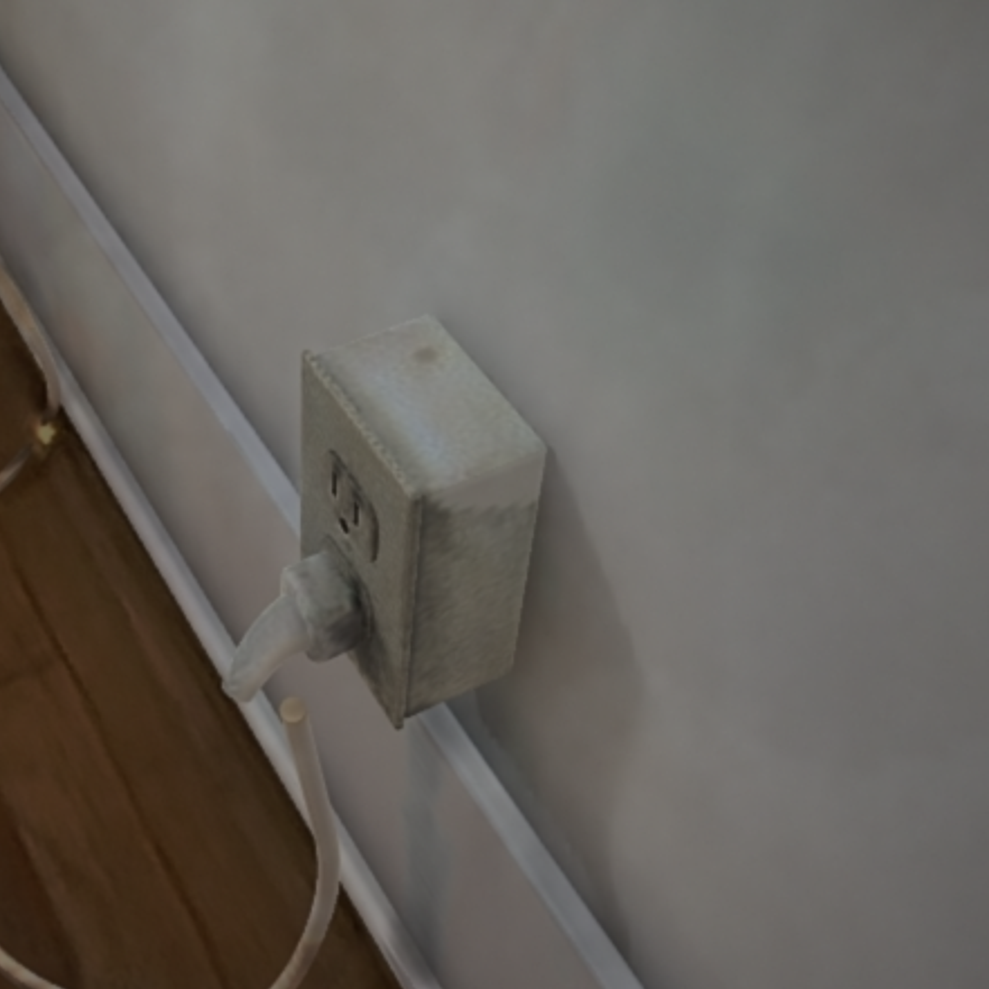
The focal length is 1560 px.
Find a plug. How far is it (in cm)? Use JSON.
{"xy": [324, 599], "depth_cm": 46.3}
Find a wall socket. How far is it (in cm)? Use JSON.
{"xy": [382, 433], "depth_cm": 42.8}
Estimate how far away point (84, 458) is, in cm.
87.6
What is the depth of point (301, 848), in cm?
70.0
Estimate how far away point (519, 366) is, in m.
0.430
